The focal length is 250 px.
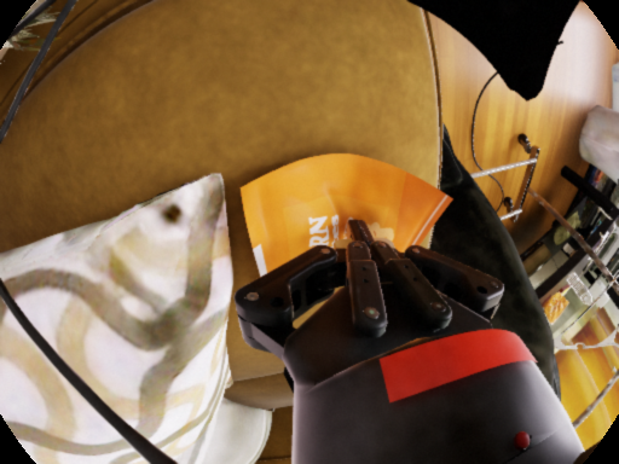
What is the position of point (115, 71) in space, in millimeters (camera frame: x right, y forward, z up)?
(-117, 93, 96)

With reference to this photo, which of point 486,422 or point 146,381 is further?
point 146,381

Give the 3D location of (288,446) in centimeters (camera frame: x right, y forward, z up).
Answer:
(-8.3, 71.4, -84.6)

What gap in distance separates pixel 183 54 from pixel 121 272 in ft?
0.433

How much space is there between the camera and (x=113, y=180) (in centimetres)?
13.1

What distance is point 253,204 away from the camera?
13.6 cm

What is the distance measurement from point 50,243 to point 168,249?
0.334ft

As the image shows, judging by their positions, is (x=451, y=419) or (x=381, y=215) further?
(x=381, y=215)

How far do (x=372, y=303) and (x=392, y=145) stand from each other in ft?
0.418

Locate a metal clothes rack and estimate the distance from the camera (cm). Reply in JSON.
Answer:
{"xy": [526, 189], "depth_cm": 73.5}

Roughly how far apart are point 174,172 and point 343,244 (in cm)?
11.5

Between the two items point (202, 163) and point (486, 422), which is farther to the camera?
point (202, 163)

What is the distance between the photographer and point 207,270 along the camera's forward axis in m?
0.150

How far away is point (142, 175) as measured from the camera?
13.4 cm

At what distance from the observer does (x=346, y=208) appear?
16.6 centimetres

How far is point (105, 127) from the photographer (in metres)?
0.110

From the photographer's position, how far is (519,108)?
0.607 m

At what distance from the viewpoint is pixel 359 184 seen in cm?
15.4
